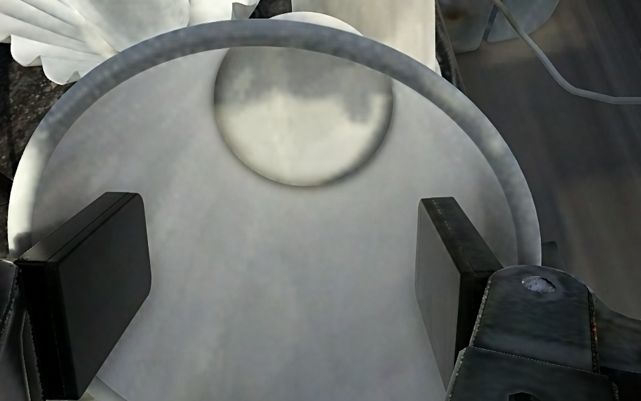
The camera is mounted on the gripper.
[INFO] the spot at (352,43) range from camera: 7.3 centimetres
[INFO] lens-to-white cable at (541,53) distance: 69.4 centimetres
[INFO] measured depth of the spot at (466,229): 8.9 centimetres
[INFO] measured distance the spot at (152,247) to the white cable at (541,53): 67.5 centimetres
